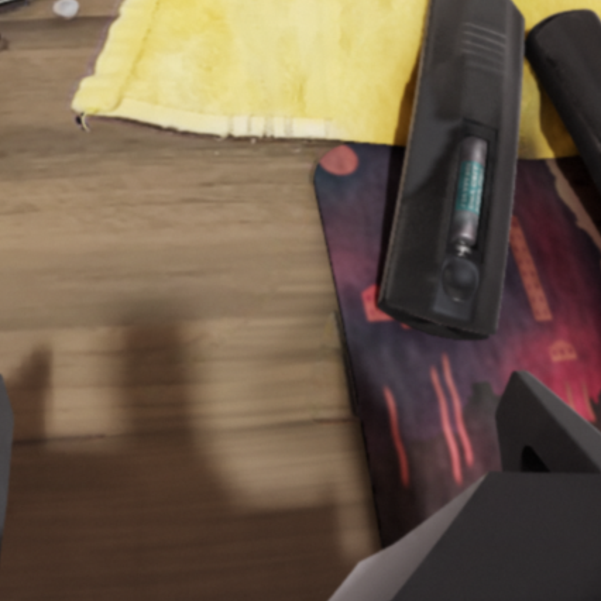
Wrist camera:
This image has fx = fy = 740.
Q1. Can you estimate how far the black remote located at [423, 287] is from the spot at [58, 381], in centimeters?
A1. 13.2 cm.

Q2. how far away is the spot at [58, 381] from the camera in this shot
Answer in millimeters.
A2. 241 mm.

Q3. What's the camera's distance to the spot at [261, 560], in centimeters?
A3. 22.7 cm.

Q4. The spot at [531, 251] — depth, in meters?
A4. 0.305 m.

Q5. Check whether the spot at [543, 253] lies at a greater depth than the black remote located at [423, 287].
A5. Yes.

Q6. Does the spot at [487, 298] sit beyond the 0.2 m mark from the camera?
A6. Yes.

